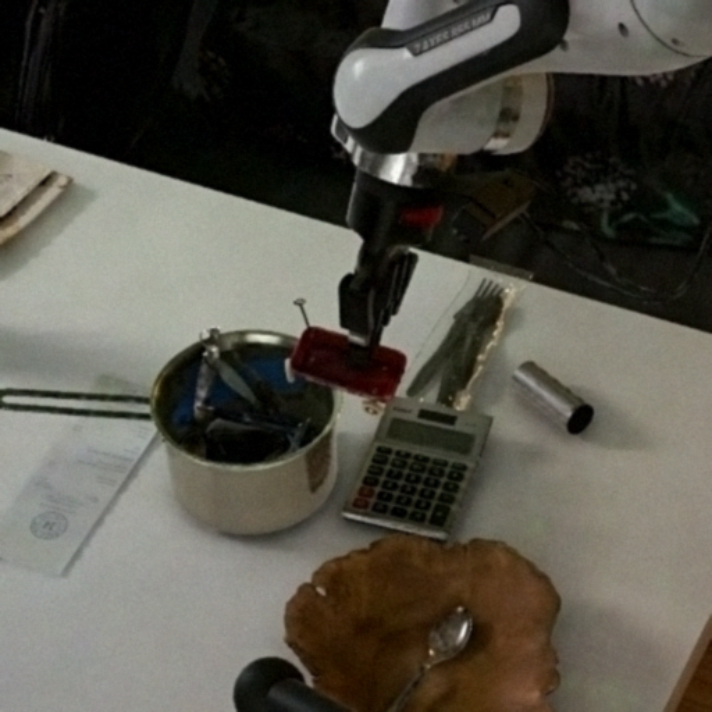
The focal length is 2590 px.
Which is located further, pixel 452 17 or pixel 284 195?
pixel 284 195

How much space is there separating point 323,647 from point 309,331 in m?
0.279

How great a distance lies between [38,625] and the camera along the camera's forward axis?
227.6cm

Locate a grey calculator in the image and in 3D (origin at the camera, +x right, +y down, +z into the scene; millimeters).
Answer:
(423, 495), at (61, 127, 2350)

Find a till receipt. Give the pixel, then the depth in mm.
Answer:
(63, 473), 2406 mm

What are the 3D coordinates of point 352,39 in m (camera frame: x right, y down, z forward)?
(-0.004, -0.366, 2.996)

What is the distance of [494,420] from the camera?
243.9 cm

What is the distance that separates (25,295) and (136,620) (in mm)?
452

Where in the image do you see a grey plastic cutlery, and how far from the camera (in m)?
(491,291), 2.543 m

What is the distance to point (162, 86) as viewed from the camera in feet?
9.963

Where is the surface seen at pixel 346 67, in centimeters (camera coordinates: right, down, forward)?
(-0.7, -22.7, 203.6)

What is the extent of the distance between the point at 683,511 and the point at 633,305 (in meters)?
0.550

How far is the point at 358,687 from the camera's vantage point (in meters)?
2.180

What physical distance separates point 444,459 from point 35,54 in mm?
802

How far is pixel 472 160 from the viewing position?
2988mm

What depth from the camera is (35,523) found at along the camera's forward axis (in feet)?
7.748

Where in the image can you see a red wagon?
(319, 352)

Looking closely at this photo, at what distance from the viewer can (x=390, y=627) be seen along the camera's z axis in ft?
7.318

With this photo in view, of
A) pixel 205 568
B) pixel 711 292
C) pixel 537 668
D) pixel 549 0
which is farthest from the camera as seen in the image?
pixel 711 292

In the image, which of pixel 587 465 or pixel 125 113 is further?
pixel 125 113

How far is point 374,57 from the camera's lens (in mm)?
2015

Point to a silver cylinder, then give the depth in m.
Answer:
(570,415), 2.400 m
